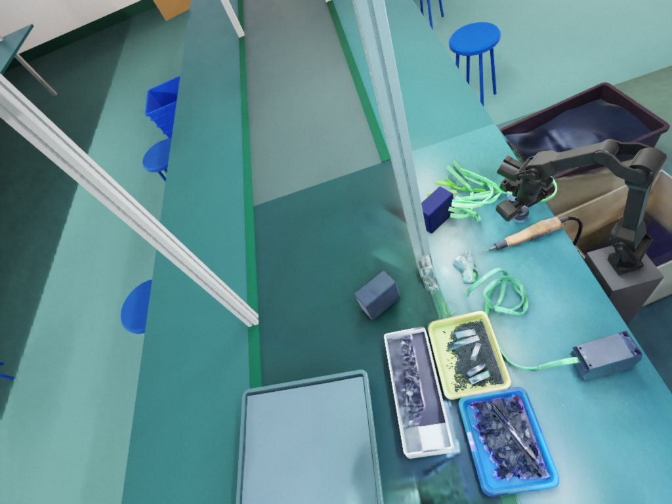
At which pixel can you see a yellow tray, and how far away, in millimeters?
[440, 351], 1192 millimeters

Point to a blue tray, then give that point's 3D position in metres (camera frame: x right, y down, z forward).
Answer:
(503,486), at (0.408, 0.573, 0.971)

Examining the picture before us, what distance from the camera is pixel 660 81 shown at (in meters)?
2.410

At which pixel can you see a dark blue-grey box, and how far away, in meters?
[378,289], 1.252 meters

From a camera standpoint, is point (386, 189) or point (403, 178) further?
point (386, 189)

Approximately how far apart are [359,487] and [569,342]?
2.270 feet

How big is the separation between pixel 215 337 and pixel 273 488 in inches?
22.57

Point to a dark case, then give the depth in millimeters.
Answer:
[601,361], 959 millimeters

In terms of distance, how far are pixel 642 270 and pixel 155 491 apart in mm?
1592

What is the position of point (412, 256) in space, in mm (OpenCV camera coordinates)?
(270, 17, 1406)

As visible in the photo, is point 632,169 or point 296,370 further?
point 296,370

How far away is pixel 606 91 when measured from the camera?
2.009 metres

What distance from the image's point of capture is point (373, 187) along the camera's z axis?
1640 mm

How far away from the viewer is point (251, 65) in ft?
8.185

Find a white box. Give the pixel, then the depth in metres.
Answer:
(418, 447), 1.073 metres

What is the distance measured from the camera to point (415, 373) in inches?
45.55

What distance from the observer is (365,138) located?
1816 millimetres

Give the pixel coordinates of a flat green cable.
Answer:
[487, 308]

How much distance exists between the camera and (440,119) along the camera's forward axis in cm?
173.7

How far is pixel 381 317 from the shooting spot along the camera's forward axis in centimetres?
131.5

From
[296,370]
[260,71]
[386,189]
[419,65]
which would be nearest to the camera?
[296,370]

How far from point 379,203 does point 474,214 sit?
39.6 centimetres

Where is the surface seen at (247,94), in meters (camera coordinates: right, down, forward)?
(-0.515, -0.917, 2.321)
